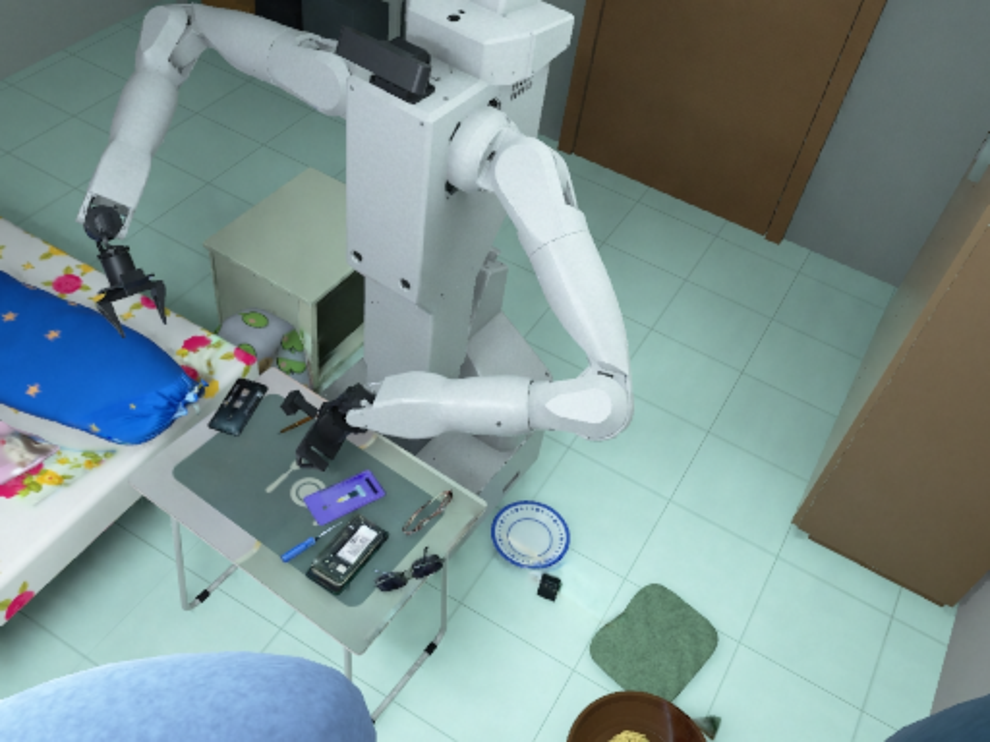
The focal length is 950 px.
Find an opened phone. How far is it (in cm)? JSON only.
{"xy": [333, 557], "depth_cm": 175.4}
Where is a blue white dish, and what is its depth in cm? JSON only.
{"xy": [526, 520], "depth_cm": 255.0}
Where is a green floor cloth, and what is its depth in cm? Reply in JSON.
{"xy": [656, 638], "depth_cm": 233.9}
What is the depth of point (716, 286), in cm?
328.7
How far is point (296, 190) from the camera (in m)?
2.794
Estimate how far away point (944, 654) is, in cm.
242.7
